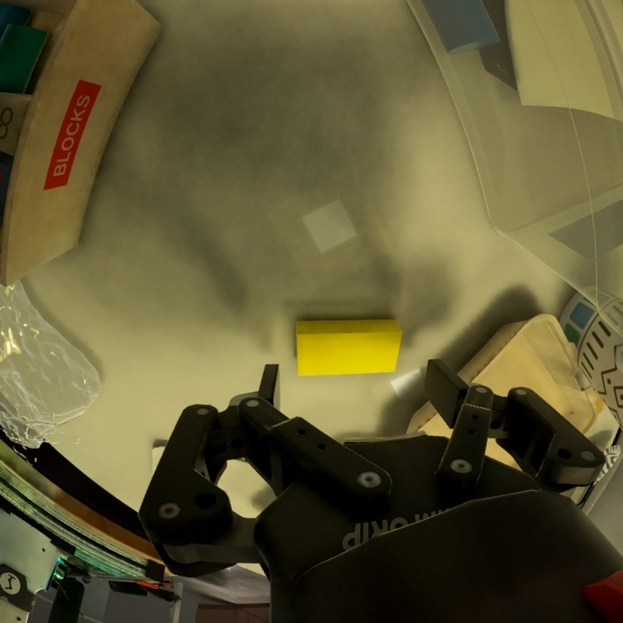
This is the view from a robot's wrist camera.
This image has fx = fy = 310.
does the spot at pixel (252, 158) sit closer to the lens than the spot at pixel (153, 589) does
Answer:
Yes.
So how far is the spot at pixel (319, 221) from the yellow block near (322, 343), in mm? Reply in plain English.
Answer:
Measured in 3D, the distance from the spot at pixel (319, 221) to the yellow block near (322, 343) is 66 mm.
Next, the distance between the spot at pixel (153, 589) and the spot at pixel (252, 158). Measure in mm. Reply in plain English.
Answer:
The spot at pixel (252, 158) lies at a distance from the spot at pixel (153, 589) of about 710 mm.
